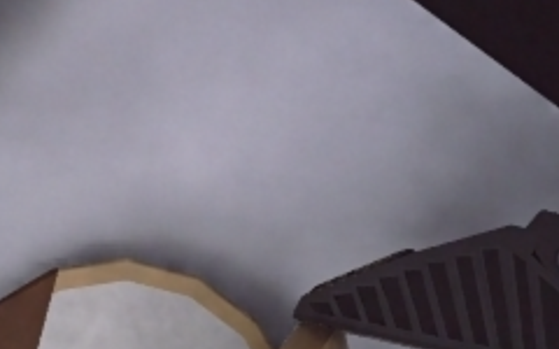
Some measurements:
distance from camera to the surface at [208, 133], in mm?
278
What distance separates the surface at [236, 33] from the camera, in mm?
281
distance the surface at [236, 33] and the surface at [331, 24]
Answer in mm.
24
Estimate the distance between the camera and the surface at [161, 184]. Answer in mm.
274
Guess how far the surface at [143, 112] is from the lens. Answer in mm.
274
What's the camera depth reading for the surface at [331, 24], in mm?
287
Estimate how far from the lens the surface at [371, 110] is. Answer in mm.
288
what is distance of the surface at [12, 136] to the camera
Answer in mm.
267
